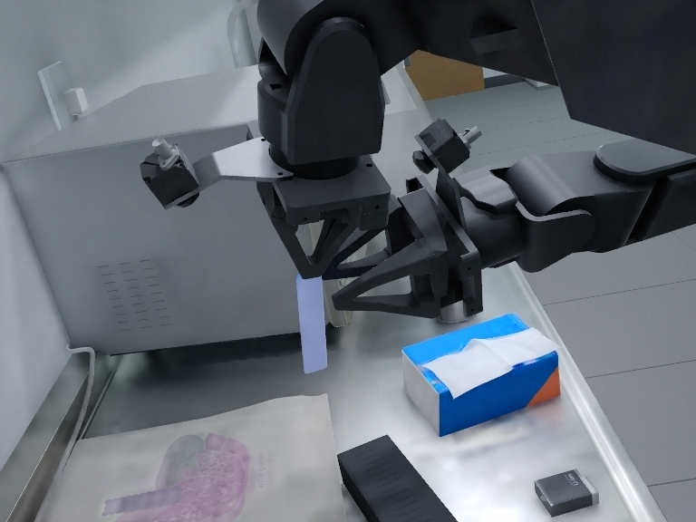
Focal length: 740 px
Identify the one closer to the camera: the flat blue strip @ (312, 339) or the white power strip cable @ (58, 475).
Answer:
the flat blue strip
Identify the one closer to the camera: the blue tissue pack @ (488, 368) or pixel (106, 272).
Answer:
the blue tissue pack @ (488, 368)
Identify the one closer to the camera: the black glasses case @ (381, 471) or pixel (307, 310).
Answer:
pixel (307, 310)
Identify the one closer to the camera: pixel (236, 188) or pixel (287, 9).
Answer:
pixel (287, 9)
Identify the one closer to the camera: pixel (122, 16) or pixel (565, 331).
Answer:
pixel (122, 16)
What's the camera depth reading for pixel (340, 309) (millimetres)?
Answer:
539 mm
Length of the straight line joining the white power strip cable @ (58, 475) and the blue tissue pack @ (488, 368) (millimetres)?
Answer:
452 mm
